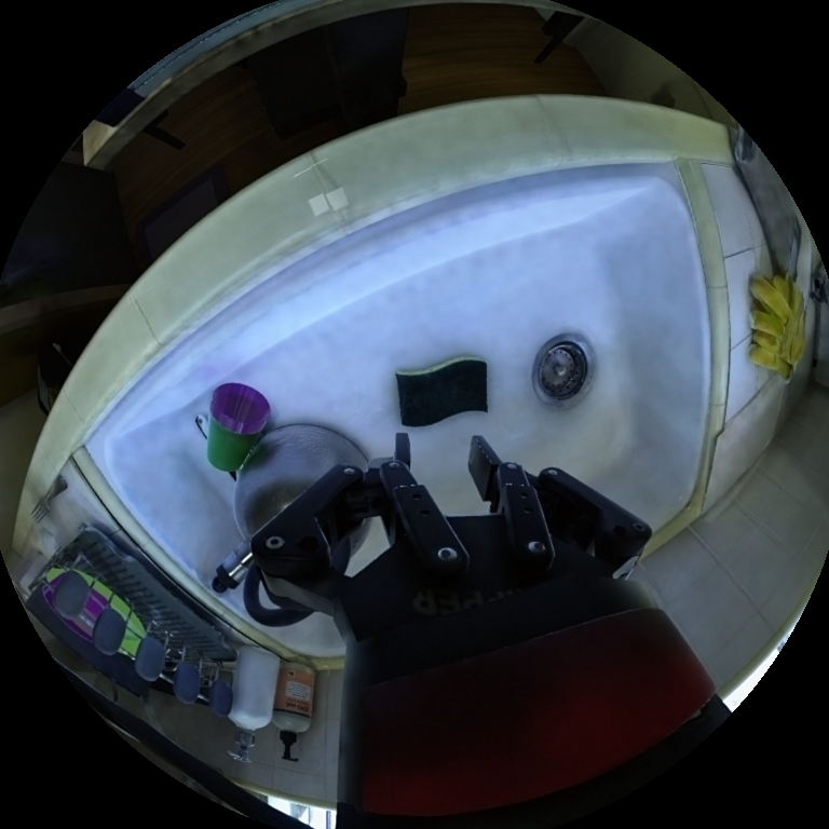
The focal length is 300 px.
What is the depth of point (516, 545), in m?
0.075
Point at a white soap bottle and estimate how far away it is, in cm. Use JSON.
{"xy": [249, 662], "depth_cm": 30.0}
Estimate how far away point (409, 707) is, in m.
0.026
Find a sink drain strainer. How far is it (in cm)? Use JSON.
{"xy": [562, 369], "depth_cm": 40.0}
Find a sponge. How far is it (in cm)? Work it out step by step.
Location: (422, 402)
Opposite edges: (399, 401), (486, 382)
Apparent size = √((486 - 399)² + (401 - 382)²) = 89 px
True size ≈ 11.1 cm
Distance = focal length · true size / apparent size = 300 · 11.1 / 89 = 37.4 cm
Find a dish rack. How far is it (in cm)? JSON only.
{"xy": [177, 626], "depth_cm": 27.1}
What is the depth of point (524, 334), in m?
0.372
